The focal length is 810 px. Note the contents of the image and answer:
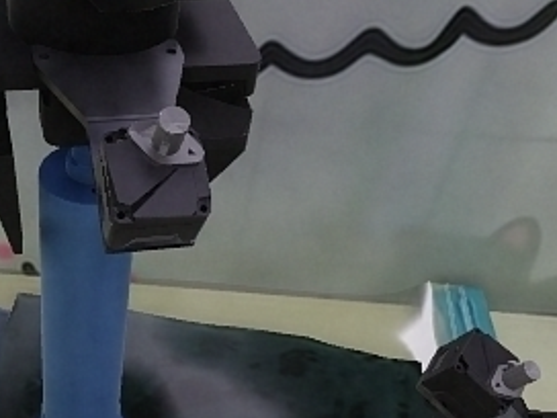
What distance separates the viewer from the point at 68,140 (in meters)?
0.258

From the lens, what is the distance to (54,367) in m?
0.369

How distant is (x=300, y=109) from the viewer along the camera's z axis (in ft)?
1.530

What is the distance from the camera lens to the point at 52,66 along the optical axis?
0.238 m

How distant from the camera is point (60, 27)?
0.242m

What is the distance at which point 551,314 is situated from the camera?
0.604 metres

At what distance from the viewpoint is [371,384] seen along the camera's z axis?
19.33 inches

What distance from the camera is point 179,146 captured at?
197 millimetres
